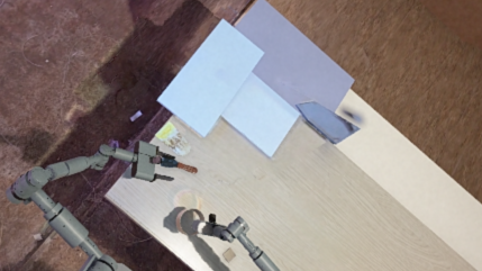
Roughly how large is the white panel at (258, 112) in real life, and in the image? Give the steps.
Real size ≈ 33.1 cm
Edges: (236, 93), (285, 135)
Apparent size = √((285 − 236)² + (135 − 93)²) = 65 px
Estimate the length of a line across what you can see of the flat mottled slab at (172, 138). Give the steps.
Real size ≈ 17.1 cm
Edges: (161, 127), (187, 153)
Apparent size = √((187 − 161)² + (153 − 127)²) = 37 px
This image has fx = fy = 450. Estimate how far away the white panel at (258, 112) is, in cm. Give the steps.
Distance = focal length × real size / apparent size = 450 × 33.1 / 65 = 229.2 cm
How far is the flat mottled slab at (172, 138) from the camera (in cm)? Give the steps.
Distance = focal length × real size / apparent size = 450 × 17.1 / 37 = 208.0 cm
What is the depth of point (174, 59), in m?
3.426
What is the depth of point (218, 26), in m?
2.340
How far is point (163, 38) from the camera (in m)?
3.447
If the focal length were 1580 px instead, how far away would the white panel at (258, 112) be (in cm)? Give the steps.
Distance = focal length × real size / apparent size = 1580 × 33.1 / 65 = 804.6 cm
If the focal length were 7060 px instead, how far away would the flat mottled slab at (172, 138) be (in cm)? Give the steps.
Distance = focal length × real size / apparent size = 7060 × 17.1 / 37 = 3262.9 cm
